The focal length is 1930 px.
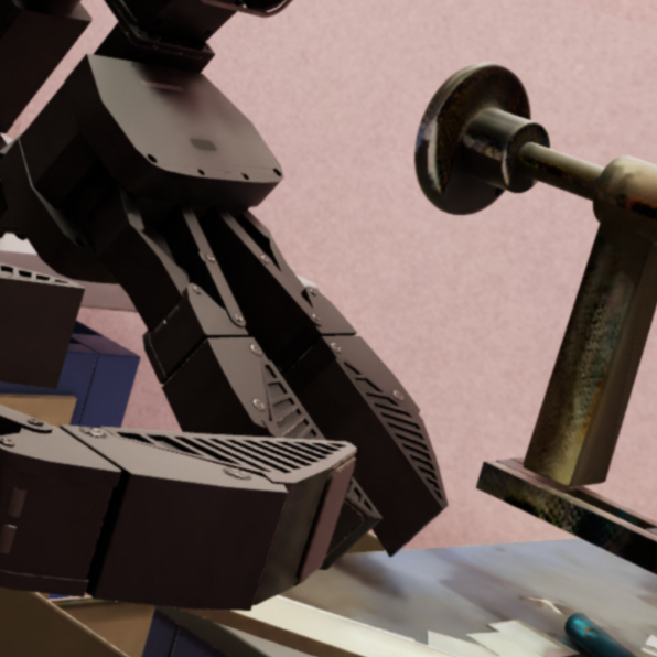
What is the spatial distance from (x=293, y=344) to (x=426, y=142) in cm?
8.2

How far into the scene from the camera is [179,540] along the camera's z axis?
1.151 feet

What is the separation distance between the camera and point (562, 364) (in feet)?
2.09

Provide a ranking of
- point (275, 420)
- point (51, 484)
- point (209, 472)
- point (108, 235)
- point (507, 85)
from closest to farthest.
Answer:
point (51, 484) < point (209, 472) < point (275, 420) < point (108, 235) < point (507, 85)

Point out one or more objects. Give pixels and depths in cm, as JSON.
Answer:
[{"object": "metal spindle", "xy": [462, 149], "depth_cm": 67.0}]

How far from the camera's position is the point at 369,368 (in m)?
0.66

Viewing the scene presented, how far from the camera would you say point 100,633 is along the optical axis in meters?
0.85

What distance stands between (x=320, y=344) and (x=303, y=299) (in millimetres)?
18

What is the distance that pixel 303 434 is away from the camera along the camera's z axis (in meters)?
0.60

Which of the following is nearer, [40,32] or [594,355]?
[594,355]

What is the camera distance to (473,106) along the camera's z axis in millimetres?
670

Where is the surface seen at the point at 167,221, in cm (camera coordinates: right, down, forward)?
(-5.4, -3.6, 65.2)

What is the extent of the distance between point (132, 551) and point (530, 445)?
31.4 cm

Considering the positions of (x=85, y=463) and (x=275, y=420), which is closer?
(x=85, y=463)

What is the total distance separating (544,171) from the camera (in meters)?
0.65

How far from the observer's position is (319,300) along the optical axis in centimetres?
67.2

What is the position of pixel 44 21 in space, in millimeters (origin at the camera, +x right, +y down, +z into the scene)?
(-103, -112, 713)
